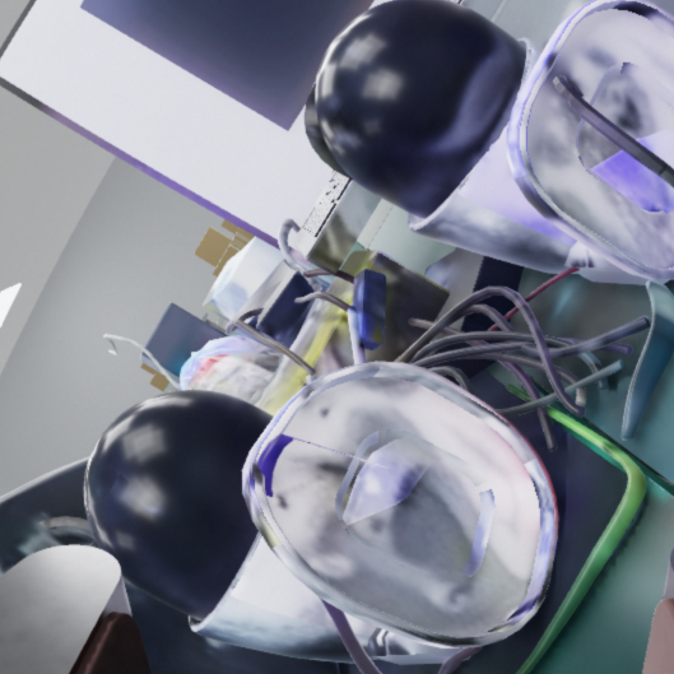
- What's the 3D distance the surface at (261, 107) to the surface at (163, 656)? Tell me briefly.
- Just about 15.7 inches.
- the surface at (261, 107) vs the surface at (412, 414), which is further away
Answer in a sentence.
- My answer is the surface at (261, 107).
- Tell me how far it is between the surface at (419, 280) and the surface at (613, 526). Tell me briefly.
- Roughly 8.5 inches in a straight line.
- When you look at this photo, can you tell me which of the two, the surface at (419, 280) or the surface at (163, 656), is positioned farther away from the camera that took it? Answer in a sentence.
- That would be the surface at (419, 280).
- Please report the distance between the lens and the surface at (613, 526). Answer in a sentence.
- It's 8.0 inches away.
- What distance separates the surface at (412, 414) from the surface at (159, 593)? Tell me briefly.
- Straight line: 5.1 inches.
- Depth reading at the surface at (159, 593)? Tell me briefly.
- Somewhere near 10.5 inches.
